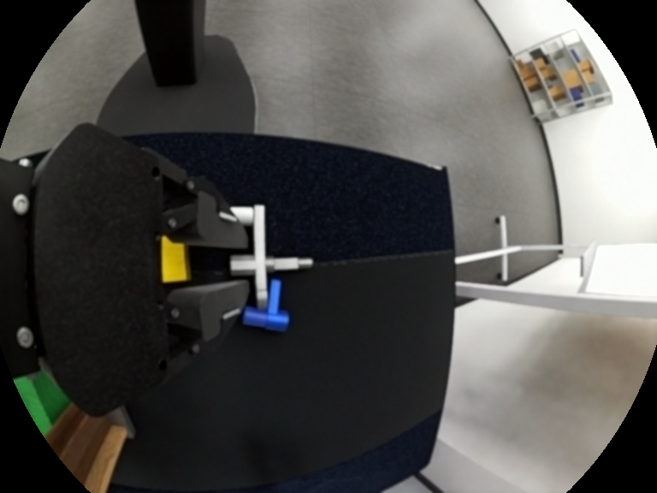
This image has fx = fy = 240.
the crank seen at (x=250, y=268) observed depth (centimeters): 19
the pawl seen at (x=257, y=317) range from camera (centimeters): 19
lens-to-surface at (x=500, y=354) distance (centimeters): 63
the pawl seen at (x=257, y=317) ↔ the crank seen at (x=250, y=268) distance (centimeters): 4
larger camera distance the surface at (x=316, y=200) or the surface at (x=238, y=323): surface at (x=316, y=200)
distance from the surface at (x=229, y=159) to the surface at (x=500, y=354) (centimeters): 95
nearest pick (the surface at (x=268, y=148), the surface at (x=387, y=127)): surface at (x=268, y=148)
